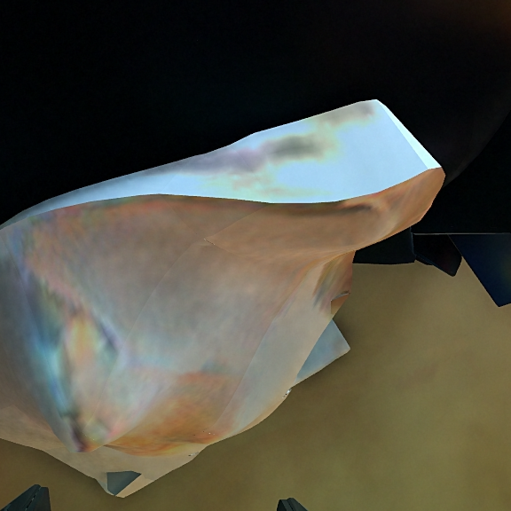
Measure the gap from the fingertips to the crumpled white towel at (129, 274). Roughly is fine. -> ~4 inches
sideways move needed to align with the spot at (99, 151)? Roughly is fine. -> 1 inch left
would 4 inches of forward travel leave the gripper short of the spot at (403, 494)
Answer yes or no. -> yes
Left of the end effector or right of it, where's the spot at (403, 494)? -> right
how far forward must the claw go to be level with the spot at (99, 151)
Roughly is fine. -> ~5 inches
